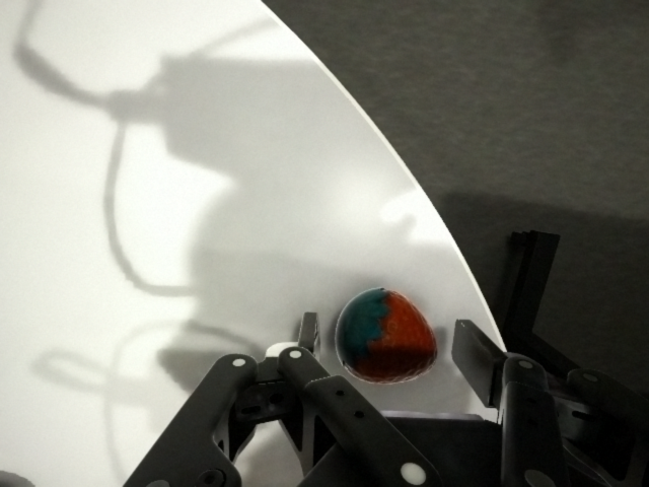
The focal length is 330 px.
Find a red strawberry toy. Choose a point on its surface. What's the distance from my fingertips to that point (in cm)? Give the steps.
Where the fingertips would meet: pixel (383, 326), depth ≈ 16.8 cm
Red strawberry toy: pixel (371, 323), depth ≈ 13.8 cm
Forward = object depth - fingertip depth = 13.8 - 16.8 = -3.0 cm
Right of the fingertips ≈ -1.0 cm
Down from the fingertips ≈ -0.9 cm
Straight-line distance = √(forward² + right² + down²) = √((-3.0)² + (-1.0)² + (-0.9)²) = 3.3 cm
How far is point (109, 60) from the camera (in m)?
0.15
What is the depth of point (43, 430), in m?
0.19
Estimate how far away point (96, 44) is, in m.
0.15
